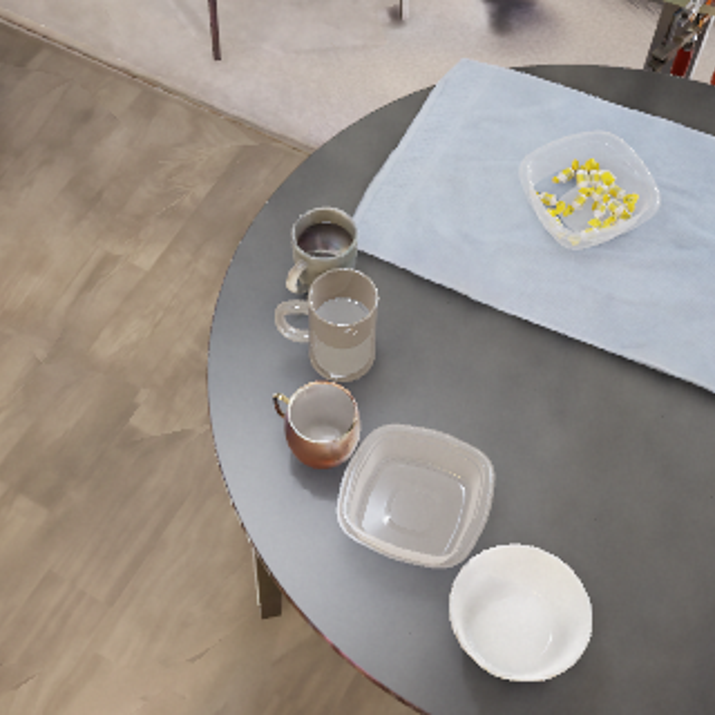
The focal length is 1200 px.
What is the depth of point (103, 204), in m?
2.771
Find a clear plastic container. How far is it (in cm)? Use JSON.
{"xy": [544, 166], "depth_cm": 173.5}
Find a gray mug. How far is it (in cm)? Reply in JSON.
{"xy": [322, 233], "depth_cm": 165.8}
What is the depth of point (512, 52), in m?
2.887
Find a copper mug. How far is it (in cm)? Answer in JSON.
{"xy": [320, 436], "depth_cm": 158.8}
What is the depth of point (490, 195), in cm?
175.4
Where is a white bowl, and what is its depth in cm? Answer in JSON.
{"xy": [519, 637], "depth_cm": 142.9}
